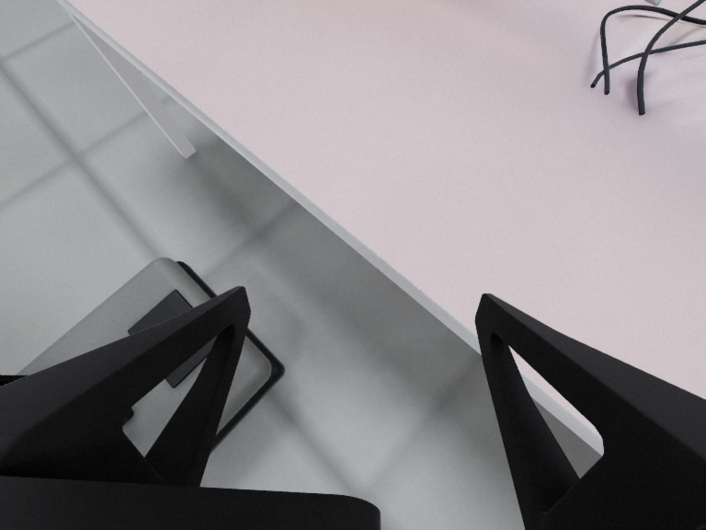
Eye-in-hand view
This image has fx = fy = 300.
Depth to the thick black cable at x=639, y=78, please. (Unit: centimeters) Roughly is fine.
about 27 centimeters

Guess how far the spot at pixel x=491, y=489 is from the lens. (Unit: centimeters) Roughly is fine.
about 79 centimeters

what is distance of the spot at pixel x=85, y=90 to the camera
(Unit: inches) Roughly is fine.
about 53 inches

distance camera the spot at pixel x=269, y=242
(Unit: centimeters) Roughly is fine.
about 106 centimeters

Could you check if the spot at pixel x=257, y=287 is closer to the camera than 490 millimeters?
nope

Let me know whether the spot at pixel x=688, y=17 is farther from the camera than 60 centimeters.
nope

